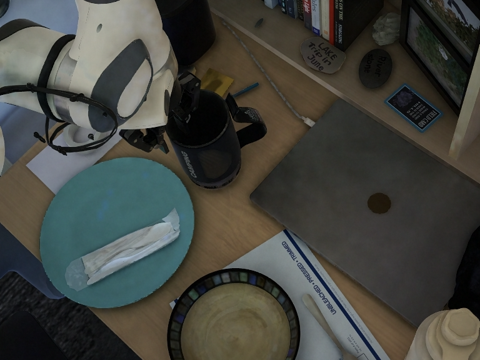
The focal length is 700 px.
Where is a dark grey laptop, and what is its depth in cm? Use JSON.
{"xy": [377, 227], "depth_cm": 112.9}
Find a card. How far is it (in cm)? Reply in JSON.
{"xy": [420, 109], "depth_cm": 120.5}
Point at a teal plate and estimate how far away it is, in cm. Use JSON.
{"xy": [141, 190], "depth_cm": 122.9}
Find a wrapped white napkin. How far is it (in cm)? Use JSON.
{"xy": [140, 242], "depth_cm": 117.5}
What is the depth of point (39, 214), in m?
1.241
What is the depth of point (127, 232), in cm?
119.7
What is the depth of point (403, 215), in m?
1.131
